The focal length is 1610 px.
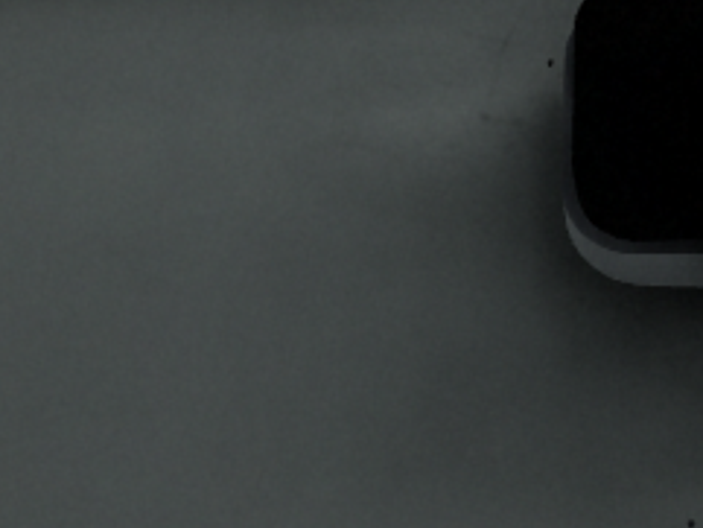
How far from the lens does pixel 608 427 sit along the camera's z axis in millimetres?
316

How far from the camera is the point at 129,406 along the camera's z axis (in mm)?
343

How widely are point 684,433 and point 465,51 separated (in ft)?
0.338

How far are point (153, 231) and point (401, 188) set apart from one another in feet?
0.187

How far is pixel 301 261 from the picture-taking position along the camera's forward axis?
0.349m

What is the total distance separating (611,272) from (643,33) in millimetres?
46

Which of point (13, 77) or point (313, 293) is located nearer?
point (313, 293)

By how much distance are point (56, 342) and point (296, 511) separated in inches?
2.74

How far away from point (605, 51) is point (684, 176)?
1.24 inches

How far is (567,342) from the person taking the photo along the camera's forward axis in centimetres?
32.6

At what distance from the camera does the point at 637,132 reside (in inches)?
11.84

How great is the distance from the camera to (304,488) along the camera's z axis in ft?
1.067

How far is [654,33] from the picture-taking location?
0.309 meters

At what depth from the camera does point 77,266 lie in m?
0.362

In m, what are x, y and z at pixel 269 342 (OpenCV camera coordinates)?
(-0.017, 0.017, 0.342)

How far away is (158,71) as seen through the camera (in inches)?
15.00

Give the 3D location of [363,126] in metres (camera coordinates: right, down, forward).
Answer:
(0.003, -0.031, 0.361)

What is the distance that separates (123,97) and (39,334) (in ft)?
0.202

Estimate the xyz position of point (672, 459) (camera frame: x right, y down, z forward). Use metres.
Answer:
(0.062, 0.037, 0.310)
